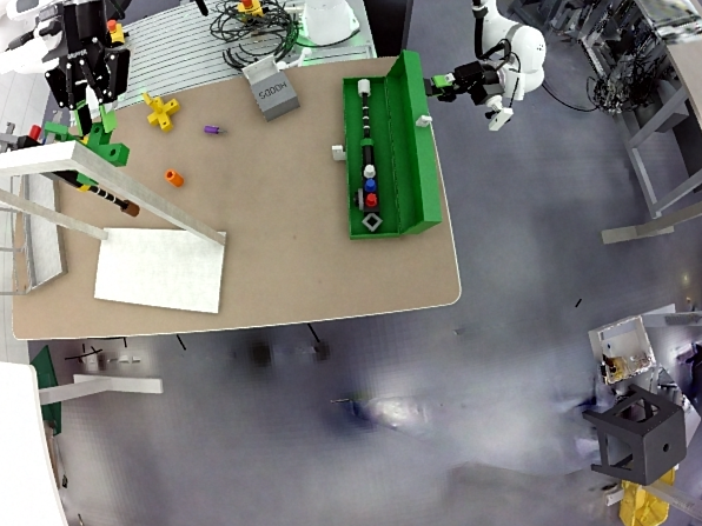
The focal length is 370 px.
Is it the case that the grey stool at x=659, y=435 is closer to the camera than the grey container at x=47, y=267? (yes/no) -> no
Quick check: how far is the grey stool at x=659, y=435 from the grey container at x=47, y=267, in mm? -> 2237
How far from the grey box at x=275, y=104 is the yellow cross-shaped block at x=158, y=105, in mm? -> 310
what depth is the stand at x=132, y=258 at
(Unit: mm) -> 751
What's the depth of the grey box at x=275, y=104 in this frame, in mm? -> 750
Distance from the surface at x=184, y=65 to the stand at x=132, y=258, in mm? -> 684
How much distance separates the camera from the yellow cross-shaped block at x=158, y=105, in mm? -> 771
